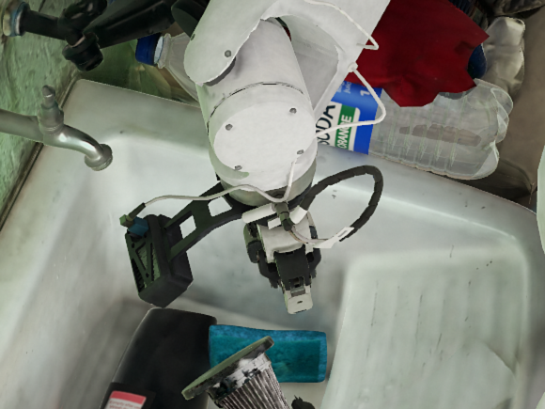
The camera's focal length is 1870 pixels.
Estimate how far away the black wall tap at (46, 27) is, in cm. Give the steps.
Real span ≈ 8.4 cm
Edge pixels: (6, 7), (103, 55)
Span in the image = √((103 - 6)² + (55 - 7)²) = 108 px
Distance from the camera = focal length × real span / span in the image = 1870 × 8.4 / 108 = 145.4 cm
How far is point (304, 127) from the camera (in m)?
1.322
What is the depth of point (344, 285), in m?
1.759
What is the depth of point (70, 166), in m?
1.652
